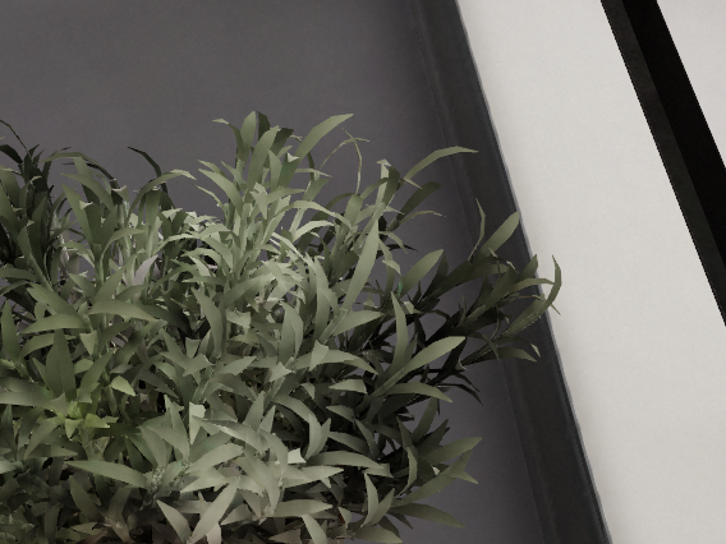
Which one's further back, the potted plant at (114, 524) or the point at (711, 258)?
the point at (711, 258)
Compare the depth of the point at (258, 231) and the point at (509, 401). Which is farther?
the point at (509, 401)
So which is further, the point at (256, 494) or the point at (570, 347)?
the point at (570, 347)
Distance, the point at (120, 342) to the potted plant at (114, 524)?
6.2cm
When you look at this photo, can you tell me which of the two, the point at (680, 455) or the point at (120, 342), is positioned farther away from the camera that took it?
the point at (680, 455)
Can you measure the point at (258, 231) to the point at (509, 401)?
17.5cm
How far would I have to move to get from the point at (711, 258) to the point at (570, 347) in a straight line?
120.2cm
